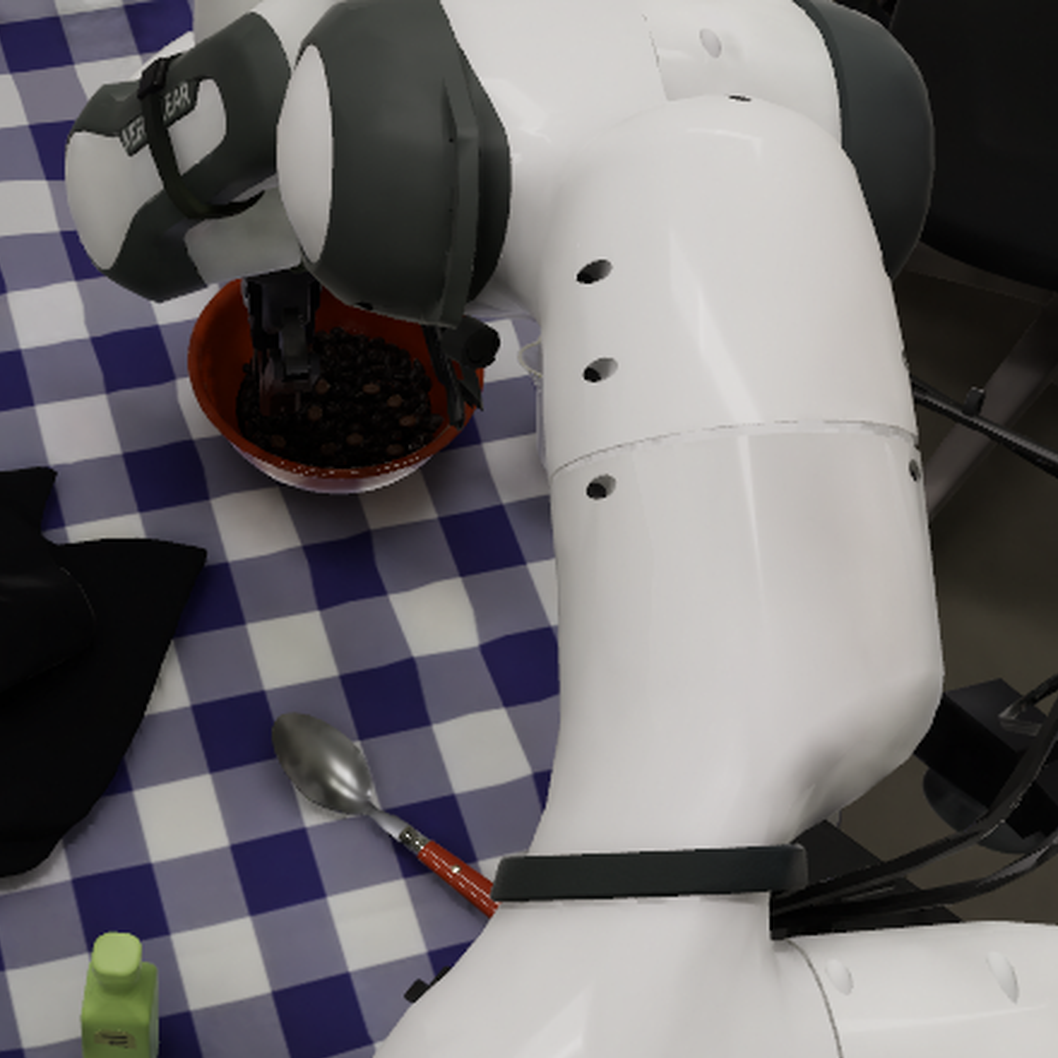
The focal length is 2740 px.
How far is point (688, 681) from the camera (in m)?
0.750
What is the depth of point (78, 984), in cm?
135.2
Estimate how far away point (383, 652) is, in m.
1.488
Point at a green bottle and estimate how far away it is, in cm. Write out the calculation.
Location: (133, 1015)
Edge pixels: (79, 1014), (158, 1014)
Size in pixels = 158 - 79 = 79 px
True size ≈ 3.7 cm
Depth = focal length * true size / size in pixels = 2740 * 3.7 / 79 = 128.3 cm
